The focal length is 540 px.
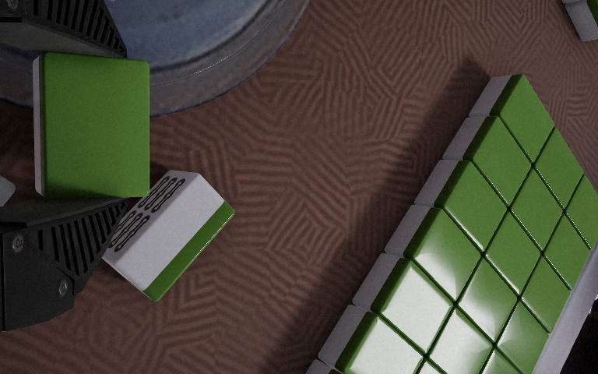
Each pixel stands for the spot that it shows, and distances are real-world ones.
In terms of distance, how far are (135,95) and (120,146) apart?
1.9cm

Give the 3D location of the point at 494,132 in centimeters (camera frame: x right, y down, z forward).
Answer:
(12.1, -3.4, 33.7)

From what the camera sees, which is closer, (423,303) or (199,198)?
(199,198)

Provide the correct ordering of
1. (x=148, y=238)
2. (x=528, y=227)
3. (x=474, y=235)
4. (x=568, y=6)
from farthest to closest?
(x=568, y=6) → (x=528, y=227) → (x=474, y=235) → (x=148, y=238)

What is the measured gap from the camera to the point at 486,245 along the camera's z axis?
34.0 cm

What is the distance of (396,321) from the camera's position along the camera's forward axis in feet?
0.993

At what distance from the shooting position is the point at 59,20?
15.0cm

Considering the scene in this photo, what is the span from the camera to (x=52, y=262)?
0.493ft

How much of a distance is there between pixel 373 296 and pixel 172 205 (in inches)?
5.47

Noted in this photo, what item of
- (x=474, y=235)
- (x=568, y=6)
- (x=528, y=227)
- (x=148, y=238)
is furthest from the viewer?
(x=568, y=6)

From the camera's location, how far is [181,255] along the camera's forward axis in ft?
0.723

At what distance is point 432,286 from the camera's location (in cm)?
31.6

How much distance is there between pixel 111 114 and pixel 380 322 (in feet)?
0.597

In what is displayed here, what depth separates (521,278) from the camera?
36.2 centimetres

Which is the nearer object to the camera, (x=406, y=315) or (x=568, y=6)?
(x=406, y=315)

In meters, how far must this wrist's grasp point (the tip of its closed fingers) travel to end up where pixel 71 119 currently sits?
0.019

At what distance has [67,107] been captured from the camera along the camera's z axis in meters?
0.182

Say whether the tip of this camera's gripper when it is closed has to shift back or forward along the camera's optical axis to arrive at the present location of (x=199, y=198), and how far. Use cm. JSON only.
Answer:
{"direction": "forward", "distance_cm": 2.1}

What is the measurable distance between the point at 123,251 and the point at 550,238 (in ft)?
0.970

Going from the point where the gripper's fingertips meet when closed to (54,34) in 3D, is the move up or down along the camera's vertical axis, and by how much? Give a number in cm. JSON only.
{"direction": "up", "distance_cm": 2.0}

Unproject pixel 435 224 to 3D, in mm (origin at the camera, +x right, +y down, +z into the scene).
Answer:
(79, 22, 314)

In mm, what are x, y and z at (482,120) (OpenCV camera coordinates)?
(116, -42, 344)

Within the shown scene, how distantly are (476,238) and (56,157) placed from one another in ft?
0.814

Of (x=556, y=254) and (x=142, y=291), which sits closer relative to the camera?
(x=142, y=291)

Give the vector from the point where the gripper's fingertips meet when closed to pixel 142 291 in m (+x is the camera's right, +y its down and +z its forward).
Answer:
(0.015, 0.063, 0.012)

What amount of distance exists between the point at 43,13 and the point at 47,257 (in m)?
0.065

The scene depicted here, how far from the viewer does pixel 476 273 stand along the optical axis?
13.26 inches
